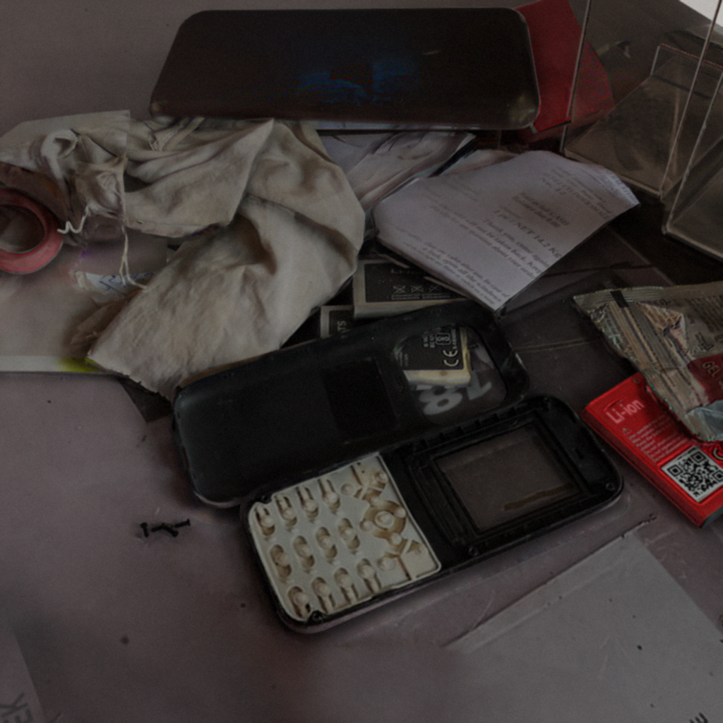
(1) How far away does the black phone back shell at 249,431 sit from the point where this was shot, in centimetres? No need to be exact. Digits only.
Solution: 29
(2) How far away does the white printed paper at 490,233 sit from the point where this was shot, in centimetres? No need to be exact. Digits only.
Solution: 34
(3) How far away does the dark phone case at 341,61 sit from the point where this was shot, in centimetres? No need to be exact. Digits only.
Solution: 36
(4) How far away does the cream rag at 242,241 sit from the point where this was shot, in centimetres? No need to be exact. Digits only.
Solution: 32
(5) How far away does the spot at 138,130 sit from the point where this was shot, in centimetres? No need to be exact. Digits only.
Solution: 35
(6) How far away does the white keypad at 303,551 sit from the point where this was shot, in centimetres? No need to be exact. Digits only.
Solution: 27
